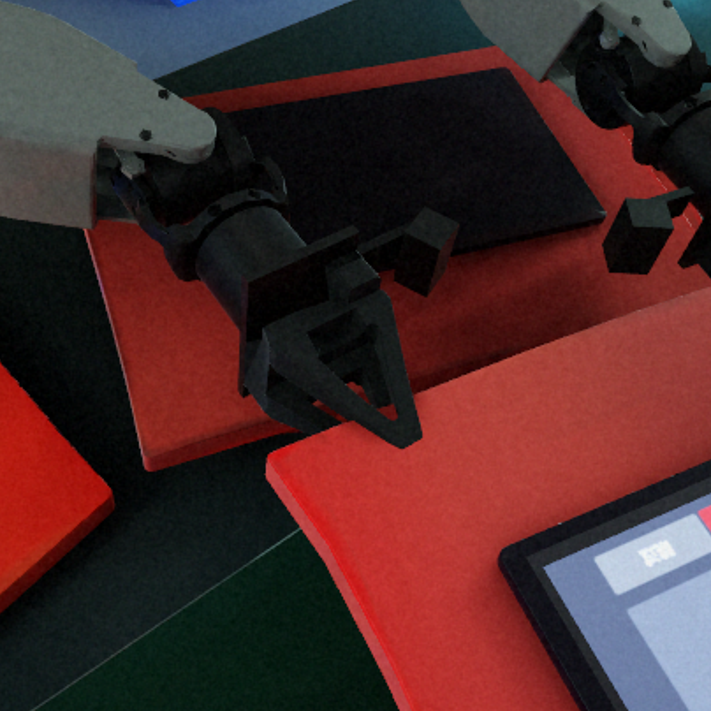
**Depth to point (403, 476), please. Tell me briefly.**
It's roughly 17.7 inches from the lens.

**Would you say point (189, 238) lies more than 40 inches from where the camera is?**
No

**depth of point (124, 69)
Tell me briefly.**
Approximately 20.5 inches.

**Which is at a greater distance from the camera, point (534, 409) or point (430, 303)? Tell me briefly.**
It's point (430, 303).

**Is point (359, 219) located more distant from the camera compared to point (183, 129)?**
Yes

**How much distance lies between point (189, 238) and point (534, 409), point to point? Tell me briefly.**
Close to 7.8 inches.

